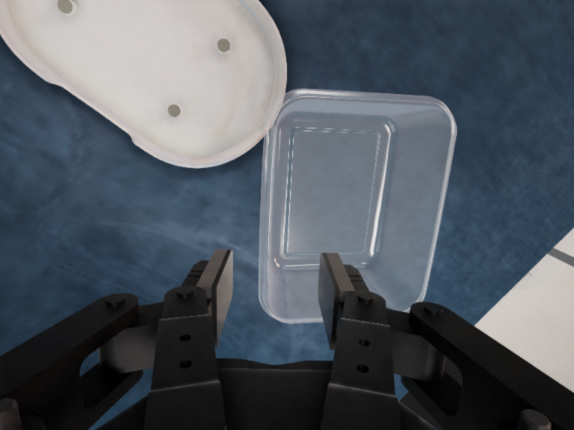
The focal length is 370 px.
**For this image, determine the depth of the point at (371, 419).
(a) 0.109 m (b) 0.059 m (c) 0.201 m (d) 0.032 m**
(b) 0.059 m

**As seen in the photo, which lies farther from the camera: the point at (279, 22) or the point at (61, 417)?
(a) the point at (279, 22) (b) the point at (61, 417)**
(a) the point at (279, 22)

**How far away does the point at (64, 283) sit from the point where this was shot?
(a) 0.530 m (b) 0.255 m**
(b) 0.255 m

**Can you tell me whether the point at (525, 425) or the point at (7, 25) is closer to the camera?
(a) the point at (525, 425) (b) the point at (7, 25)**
(a) the point at (525, 425)

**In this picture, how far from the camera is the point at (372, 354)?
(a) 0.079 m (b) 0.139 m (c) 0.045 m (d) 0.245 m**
(a) 0.079 m

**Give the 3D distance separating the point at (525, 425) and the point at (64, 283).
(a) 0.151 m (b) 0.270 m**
(b) 0.270 m

